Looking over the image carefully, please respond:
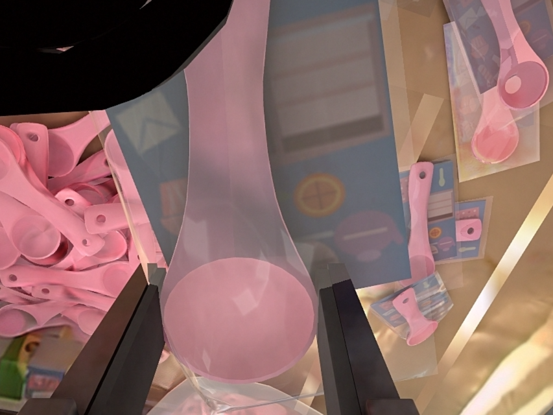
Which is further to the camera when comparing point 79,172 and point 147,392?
point 79,172

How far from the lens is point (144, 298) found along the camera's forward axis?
0.09 metres

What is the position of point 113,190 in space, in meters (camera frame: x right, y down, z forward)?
(-0.136, -0.014, 0.339)

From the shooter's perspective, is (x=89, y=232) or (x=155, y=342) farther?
(x=89, y=232)

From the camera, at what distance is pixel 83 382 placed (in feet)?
0.22

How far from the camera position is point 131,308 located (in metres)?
0.08

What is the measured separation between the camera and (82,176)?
1.078ft

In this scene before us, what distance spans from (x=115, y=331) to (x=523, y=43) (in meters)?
0.33

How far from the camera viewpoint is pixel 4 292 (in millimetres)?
349

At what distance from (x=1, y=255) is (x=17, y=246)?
0.095 ft

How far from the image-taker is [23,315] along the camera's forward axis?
36.6cm

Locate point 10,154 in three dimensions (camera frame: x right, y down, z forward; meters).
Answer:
(-0.181, -0.036, 0.277)

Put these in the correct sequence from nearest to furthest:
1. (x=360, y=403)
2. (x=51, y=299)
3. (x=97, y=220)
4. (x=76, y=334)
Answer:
(x=360, y=403) < (x=97, y=220) < (x=51, y=299) < (x=76, y=334)

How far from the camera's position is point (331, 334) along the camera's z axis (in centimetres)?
7.7

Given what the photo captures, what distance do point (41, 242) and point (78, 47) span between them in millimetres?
352

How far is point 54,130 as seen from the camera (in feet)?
1.01
